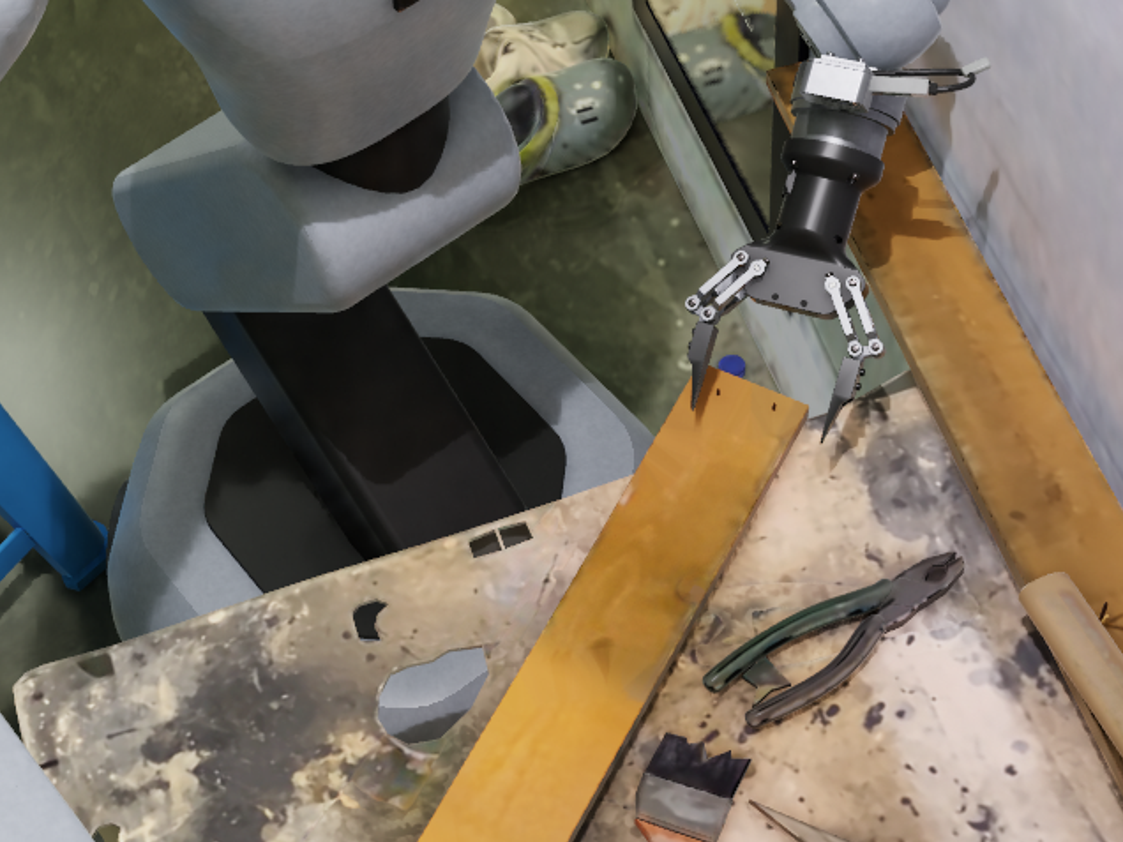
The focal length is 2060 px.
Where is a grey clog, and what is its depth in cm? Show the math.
Location: (539, 119)
Edge pixels: (560, 69), (585, 163)
Size in the image = √((585 - 560)² + (163 - 69)²) = 97 px
True size ≈ 11.7 cm
Distance from the camera = focal length · true size / size in the image = 2060 · 11.7 / 97 = 248.5 cm
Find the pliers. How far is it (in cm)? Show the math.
Location: (892, 601)
Edge pixels: (755, 686), (963, 561)
Size in the image = √((963 - 755)² + (686 - 561)²) = 243 px
True size ≈ 16.5 cm
Distance from the camera = focal length · true size / size in the image = 2060 · 16.5 / 243 = 139.9 cm
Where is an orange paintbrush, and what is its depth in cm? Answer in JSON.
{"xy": [703, 798], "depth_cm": 133.0}
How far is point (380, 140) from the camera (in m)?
1.360
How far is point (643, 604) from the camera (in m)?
1.395
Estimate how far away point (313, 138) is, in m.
1.314
